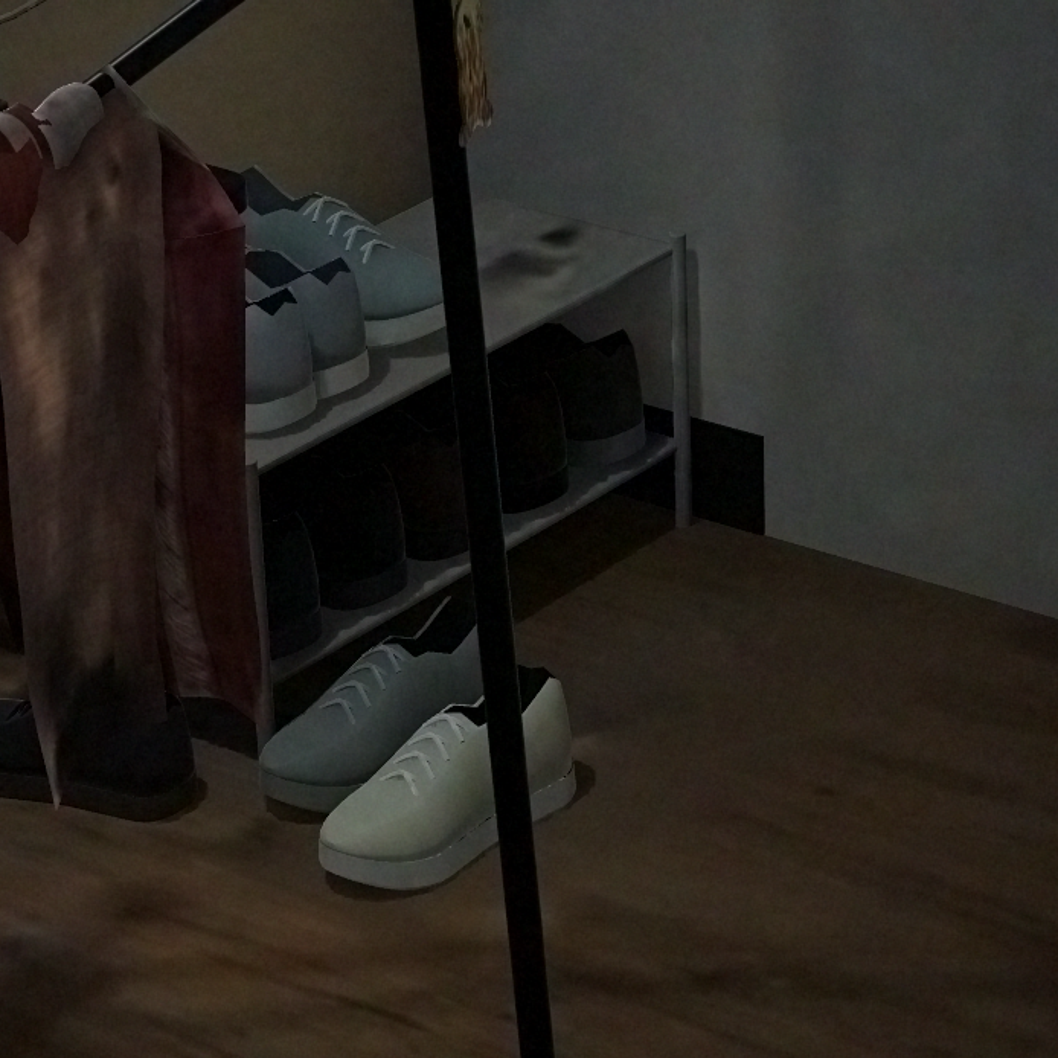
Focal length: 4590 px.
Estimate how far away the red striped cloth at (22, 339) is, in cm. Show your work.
Real size ≈ 31.5 cm
Edges: (13, 105), (40, 743)
Size in the image = sqrt((40 - 13)^2 + (743 - 105)^2) = 639 px
Distance = focal length * real size / size in the image = 4590 * 31.5 / 639 = 226.3 cm
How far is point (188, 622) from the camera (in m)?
2.25
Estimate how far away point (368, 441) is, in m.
4.10
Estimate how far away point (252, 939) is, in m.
3.70
